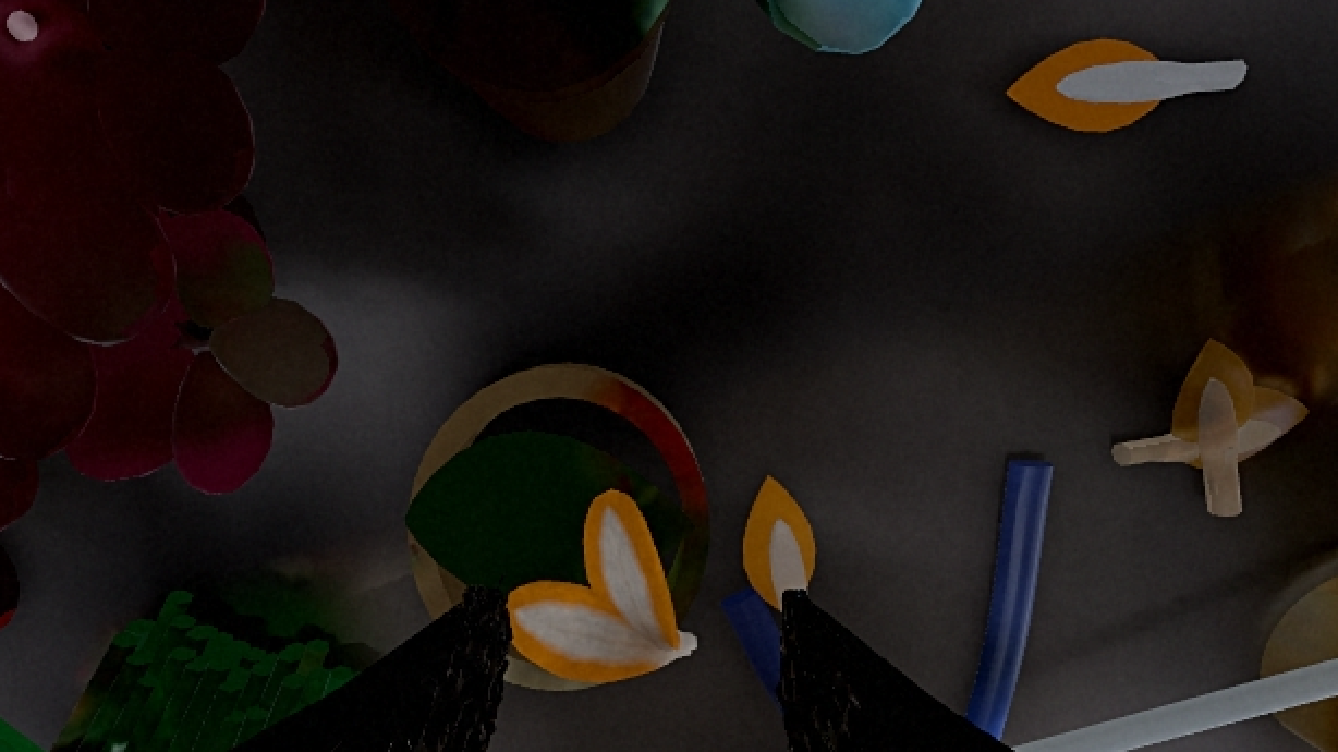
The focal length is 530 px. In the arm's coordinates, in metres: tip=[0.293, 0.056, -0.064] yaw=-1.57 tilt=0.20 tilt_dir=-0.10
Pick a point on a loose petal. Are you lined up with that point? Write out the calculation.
Loose petal: pixel (1088, 70)
Spot straight below the gripper: (642, 541)
Gap right in the picture ≈ 0.104 m
Gap up in the picture ≈ 0.113 m
Picture right, in the arm's axes = (cos(yaw), sin(yaw)) = (cos(-1.57), sin(-1.57)) = (0.001, -1.000)
Picture up, in the arm's axes = (-sin(yaw), cos(yaw)) = (1.000, 0.001)
Move = gap right × picture right + gap up × picture up = 0.104 × (0.001, -1.000) + 0.113 × (1.000, 0.001) = (0.113, -0.104) m
Goal = tip + move = (0.293, 0.056) + (0.113, -0.104) = (0.406, -0.048) m
Length of the move = √(0.113² + (-0.104)²) = 0.154 m
Lined up (within 0.02 m)? 0.154 ≥ 0.02, so no
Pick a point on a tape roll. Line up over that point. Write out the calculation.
Tape roll: pixel (548, 376)
Spot straight below the gripper: (642, 541)
Gap right in the picture ≈ -0.025 m
Gap up in the picture ≈ 0.036 m
Picture right, in the arm's axes = (cos(yaw), sin(yaw)) = (cos(-1.57), sin(-1.57)) = (0.001, -1.000)
Picture up, in the arm's axes = (-sin(yaw), cos(yaw)) = (1.000, 0.001)
Move = gap right × picture right + gap up × picture up = -0.025 × (0.001, -1.000) + 0.036 × (1.000, 0.001) = (0.036, 0.025) m
Goal = tip + move = (0.293, 0.056) + (0.036, 0.025) = (0.329, 0.081) m
Length of the move = √(0.036² + 0.025²) = 0.044 m
Lined up before moving (within 0.02 m)? 0.044 ≥ 0.02, so no
